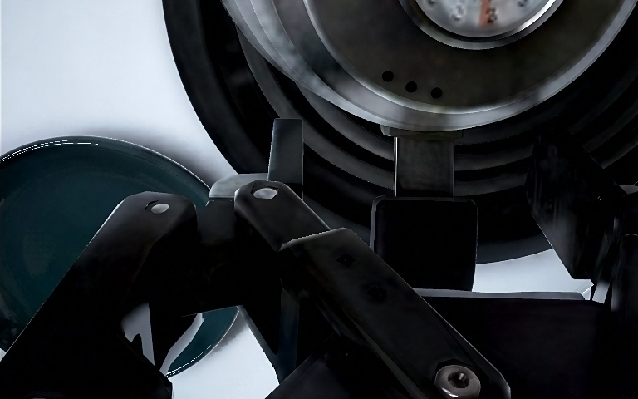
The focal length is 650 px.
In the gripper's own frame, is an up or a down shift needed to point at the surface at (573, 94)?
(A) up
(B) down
B

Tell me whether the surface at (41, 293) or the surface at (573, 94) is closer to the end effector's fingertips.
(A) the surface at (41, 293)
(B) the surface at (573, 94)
B

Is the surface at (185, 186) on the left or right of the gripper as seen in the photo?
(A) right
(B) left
B

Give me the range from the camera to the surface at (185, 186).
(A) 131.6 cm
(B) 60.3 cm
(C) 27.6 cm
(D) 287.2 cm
C

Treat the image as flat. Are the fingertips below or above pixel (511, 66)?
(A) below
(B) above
A

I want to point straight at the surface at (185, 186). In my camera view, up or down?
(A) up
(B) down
B

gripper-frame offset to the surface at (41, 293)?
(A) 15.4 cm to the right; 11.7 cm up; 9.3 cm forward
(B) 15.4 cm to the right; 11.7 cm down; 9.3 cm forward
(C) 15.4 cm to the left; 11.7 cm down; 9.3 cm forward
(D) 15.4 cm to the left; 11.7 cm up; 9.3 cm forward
C

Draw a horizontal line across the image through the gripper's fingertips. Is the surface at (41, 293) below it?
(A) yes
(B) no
A

